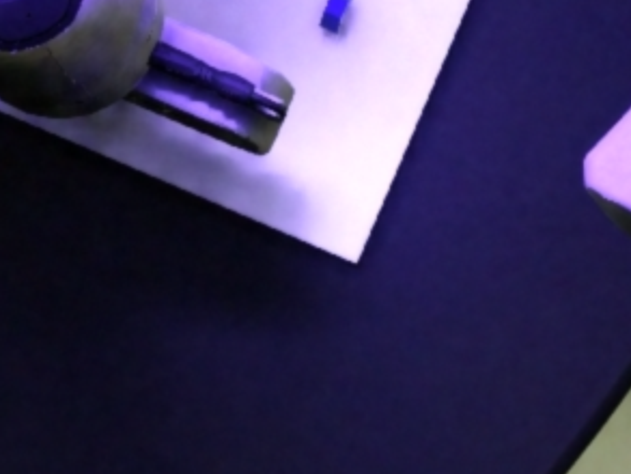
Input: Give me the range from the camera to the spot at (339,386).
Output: The range from the camera to the spot at (339,386) is 1084 millimetres.
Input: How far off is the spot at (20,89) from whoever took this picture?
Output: The camera is separated from the spot at (20,89) by 805 millimetres.
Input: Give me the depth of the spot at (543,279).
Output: The estimated depth of the spot at (543,279) from the camera is 1084 millimetres.
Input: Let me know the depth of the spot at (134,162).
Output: The distance from the camera to the spot at (134,162) is 1085 millimetres.
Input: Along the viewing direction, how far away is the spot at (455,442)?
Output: Seen from the camera, the spot at (455,442) lies at a depth of 1080 millimetres.
